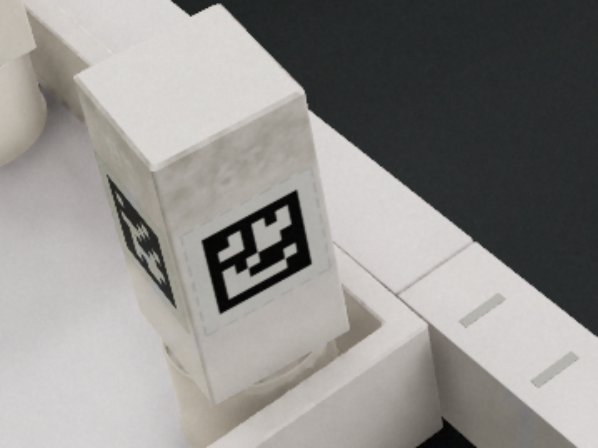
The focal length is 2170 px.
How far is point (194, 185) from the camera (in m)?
0.364
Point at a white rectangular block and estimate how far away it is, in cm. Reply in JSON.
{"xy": [199, 159], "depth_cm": 36.1}
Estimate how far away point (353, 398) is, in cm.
40.2
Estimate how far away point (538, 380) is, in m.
0.393
